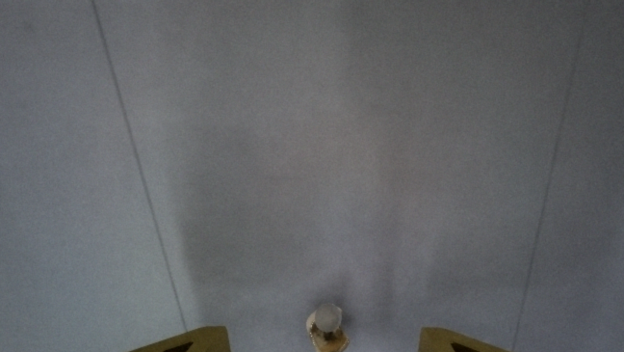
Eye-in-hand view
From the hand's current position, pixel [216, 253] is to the left.
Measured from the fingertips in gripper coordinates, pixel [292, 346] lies 1.0 cm to the left, 1.9 cm down and 1.5 cm forward.
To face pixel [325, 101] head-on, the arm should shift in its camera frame up.
